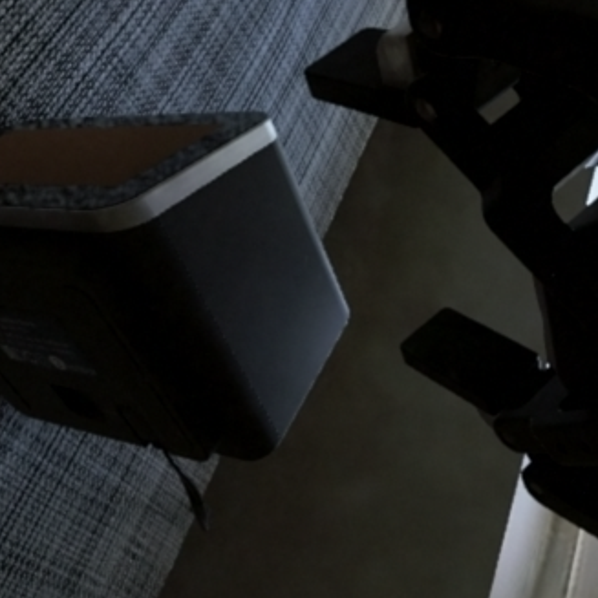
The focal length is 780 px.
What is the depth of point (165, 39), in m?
0.293
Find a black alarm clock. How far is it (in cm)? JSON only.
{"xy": [63, 280], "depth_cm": 16.2}
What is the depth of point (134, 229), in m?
0.154
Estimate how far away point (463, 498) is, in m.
0.366
